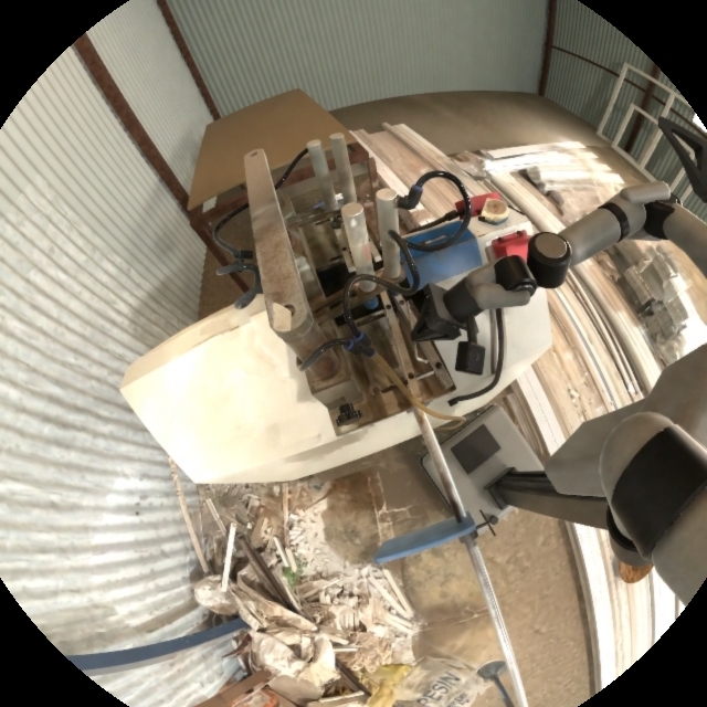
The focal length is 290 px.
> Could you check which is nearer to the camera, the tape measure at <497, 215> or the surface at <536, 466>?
Should be the tape measure at <497, 215>.
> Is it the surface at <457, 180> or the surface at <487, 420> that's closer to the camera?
Pretty sure it's the surface at <457, 180>.
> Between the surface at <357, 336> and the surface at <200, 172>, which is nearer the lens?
The surface at <357, 336>, it seems.
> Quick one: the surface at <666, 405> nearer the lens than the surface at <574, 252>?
Yes.
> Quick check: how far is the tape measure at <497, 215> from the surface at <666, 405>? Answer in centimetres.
Looks like 50.6 centimetres.
